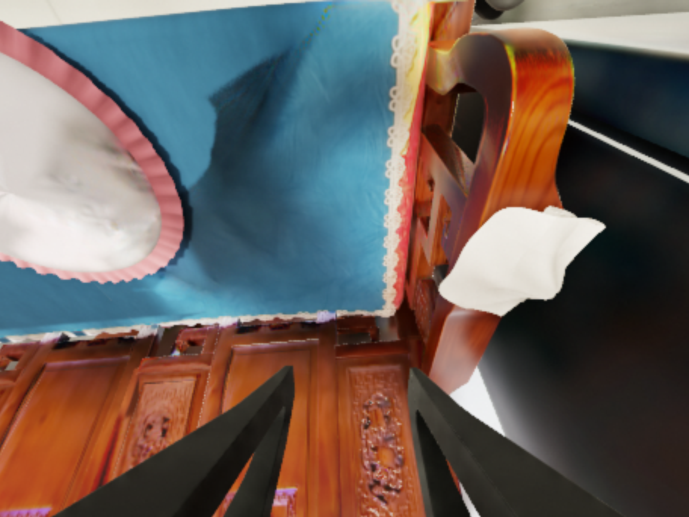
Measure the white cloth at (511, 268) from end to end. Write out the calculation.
Physical span: about 12.4 cm
Endpoints: (481, 309), (556, 207)
Span in pixels = sqrt((556 - 481)^2 + (309 - 207)^2) = 127 px
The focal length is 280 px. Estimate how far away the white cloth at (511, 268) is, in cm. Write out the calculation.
Distance = focal length * physical span / span in pixels = 280 * 12.4 / 127 = 27.3 cm
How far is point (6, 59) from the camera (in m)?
0.324
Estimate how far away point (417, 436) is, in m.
0.093
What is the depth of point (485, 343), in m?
0.418
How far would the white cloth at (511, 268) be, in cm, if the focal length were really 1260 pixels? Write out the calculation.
Distance = focal length * physical span / span in pixels = 1260 * 12.4 / 127 = 123.0 cm
